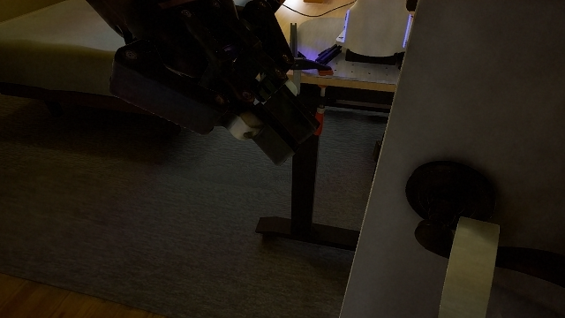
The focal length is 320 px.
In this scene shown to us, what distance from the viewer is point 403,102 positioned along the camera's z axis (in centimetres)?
23.8

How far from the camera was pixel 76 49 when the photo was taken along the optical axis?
1.490 metres

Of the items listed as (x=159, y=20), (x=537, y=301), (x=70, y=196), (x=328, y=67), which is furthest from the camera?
(x=70, y=196)

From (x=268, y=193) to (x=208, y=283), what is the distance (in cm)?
50.2

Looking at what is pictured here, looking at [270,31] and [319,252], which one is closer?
[270,31]

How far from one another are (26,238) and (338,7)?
1.557 metres

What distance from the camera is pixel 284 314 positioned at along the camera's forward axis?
1.074 metres

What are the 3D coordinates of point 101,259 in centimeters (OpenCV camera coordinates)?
(-70.4, 39.1, 123.5)

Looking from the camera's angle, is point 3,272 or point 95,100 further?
point 95,100

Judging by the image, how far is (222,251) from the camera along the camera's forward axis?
126.2cm

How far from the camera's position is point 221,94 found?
17.5 cm

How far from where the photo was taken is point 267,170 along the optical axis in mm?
1634

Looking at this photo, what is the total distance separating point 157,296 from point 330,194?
83.2 cm

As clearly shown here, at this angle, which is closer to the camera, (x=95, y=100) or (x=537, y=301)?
(x=537, y=301)

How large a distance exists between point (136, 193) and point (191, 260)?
0.496 m

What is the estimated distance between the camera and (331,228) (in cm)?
125.1

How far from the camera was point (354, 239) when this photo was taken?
120.9 centimetres

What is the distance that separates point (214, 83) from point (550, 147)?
0.702ft

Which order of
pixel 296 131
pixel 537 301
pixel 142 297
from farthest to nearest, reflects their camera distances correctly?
pixel 142 297 > pixel 537 301 > pixel 296 131

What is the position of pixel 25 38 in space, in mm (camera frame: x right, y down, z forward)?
(-1271, -595, 1564)

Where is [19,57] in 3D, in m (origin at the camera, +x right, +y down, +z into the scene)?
(-1.307, -0.503, 1.577)

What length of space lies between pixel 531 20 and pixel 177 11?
195 millimetres

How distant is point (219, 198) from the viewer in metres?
1.482
